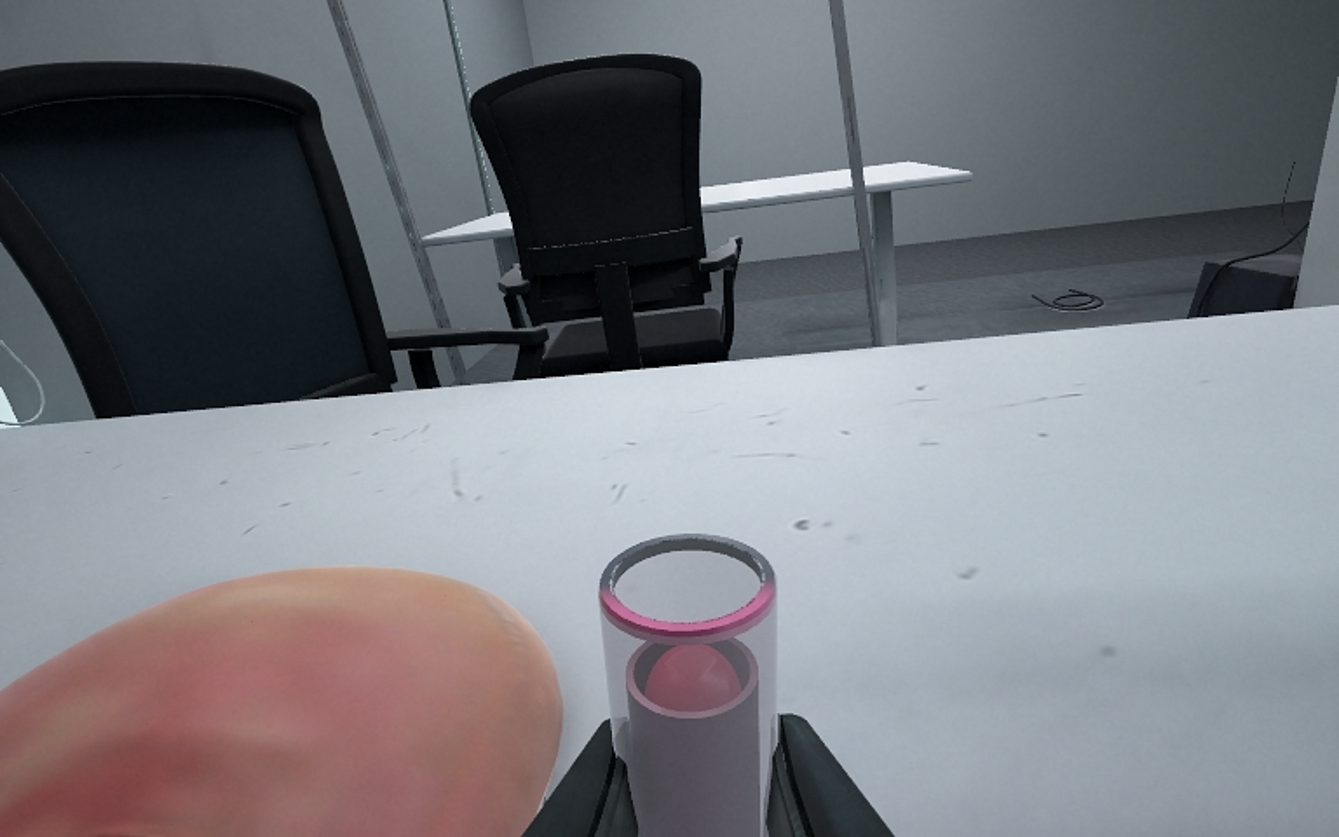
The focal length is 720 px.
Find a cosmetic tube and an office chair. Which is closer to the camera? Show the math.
Cosmetic tube: at (691, 619), depth ≈ 6.9 cm
Office chair: at (557, 147), depth ≈ 145.9 cm
Depths: 6.9 < 145.9
Closer: cosmetic tube
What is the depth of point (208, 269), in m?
0.991
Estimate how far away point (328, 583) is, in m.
0.180
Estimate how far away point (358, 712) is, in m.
0.141
